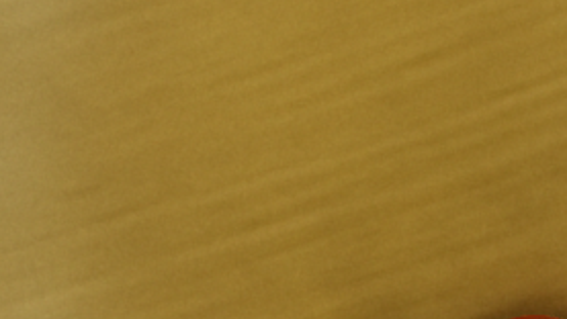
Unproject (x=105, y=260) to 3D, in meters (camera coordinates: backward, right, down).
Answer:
(-0.167, -0.038, 0.022)

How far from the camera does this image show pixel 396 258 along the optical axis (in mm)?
159

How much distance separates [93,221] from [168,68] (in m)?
0.037

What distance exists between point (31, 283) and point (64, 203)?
20 mm

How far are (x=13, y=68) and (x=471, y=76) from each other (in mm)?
94

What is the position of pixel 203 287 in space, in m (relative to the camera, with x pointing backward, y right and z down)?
(-0.165, -0.017, 0.028)

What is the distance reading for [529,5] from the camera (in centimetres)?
14.9

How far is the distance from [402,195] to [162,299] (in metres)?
0.057

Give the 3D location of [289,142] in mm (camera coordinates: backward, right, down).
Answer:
(-159, 2, -4)

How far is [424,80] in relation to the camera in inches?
6.04

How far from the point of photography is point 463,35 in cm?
15.1

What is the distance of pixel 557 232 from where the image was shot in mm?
153

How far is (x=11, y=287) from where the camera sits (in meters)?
0.171

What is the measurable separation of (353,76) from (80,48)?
0.182 ft

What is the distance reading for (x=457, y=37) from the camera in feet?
0.497

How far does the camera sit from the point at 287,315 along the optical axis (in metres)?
0.163

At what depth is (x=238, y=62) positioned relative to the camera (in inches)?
6.23
